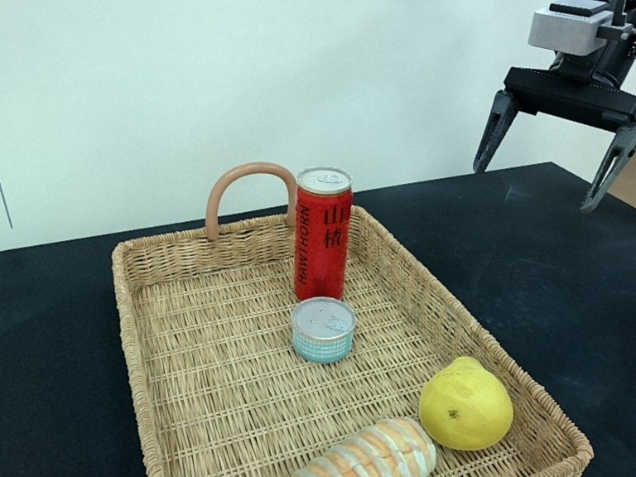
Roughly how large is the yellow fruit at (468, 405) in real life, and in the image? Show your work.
Physical span ≈ 6.6 cm
Edges: (435, 439), (496, 378)
Apparent span = √((496 − 435)² + (439 − 378)²) = 86 px
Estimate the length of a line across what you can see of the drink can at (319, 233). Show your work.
Physical span ≈ 5.3 cm
Edges: (294, 233), (348, 235)
Apparent span = √((348 − 294)² + (235 − 233)²) = 54 px
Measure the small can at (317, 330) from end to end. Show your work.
Physical span ≈ 5.6 cm
Edges: (293, 330), (353, 330)
Apparent span = 353 − 293 = 60 px
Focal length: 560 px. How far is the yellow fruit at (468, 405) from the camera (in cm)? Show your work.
Depth = focal length × physical span / apparent span = 560 × 6.6 / 86 = 43.0 cm
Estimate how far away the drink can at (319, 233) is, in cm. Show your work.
Depth = focal length × physical span / apparent span = 560 × 5.3 / 54 = 55.0 cm
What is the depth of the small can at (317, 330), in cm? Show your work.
Depth = focal length × physical span / apparent span = 560 × 5.6 / 60 = 52.3 cm
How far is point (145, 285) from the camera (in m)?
0.619
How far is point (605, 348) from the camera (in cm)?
56.5
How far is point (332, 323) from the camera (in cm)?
52.0
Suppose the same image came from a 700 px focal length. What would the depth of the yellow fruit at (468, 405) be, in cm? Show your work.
Depth = focal length × physical span / apparent span = 700 × 6.6 / 86 = 53.7 cm
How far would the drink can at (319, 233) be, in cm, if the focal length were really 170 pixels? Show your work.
Depth = focal length × physical span / apparent span = 170 × 5.3 / 54 = 16.7 cm
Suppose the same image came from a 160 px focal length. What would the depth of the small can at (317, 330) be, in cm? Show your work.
Depth = focal length × physical span / apparent span = 160 × 5.6 / 60 = 14.9 cm
